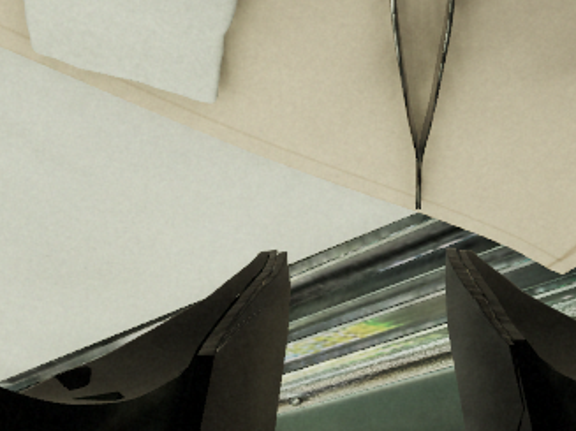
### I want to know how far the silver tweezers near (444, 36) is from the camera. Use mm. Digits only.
170

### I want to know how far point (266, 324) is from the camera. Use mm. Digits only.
121

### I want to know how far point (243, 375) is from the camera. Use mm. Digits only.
106

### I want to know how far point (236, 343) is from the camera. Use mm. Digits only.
101

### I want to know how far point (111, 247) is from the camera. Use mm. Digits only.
293

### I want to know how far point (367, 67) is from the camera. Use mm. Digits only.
192

